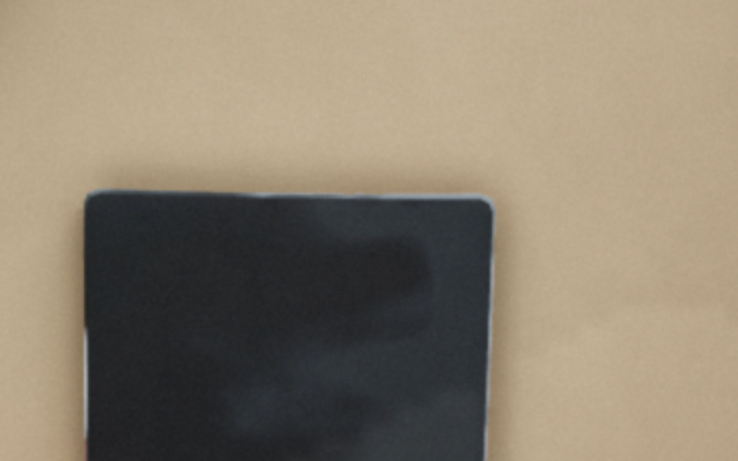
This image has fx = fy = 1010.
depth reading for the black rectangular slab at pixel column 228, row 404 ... 17.8 cm
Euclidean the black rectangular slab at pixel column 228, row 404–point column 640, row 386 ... 7.5 cm
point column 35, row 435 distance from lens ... 18.4 cm
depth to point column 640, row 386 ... 18.4 cm
